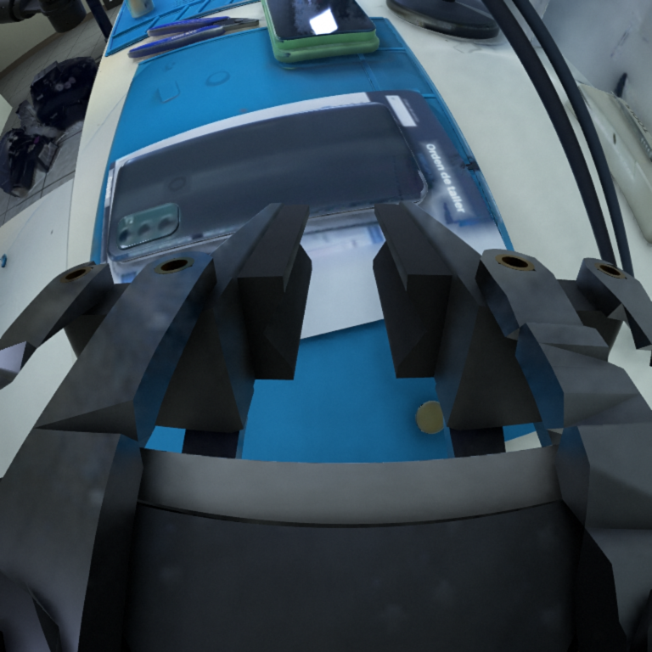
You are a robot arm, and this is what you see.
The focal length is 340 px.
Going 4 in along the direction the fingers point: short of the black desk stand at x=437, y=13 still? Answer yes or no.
Yes.

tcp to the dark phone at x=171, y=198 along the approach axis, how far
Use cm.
Around 6.6 cm.

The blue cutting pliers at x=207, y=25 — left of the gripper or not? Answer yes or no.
Yes.

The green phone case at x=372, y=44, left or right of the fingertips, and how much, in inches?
Right 0.9 in.

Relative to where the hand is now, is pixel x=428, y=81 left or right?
Right.

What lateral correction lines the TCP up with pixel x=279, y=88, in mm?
Left 41 mm.

